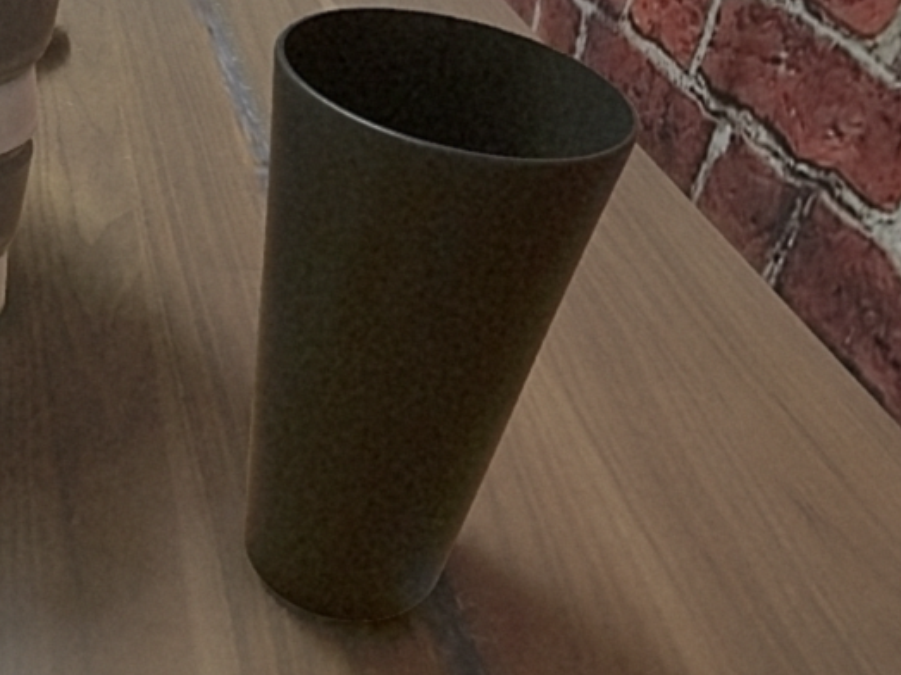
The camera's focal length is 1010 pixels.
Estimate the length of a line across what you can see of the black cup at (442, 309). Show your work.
Real span ≈ 17.3 cm
Opposite edges: (424, 597), (461, 19)
Span in the image = √((461 − 424)² + (597 − 19)²) = 579 px
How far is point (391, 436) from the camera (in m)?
0.269
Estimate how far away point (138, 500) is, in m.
0.355
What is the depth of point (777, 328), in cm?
53.1
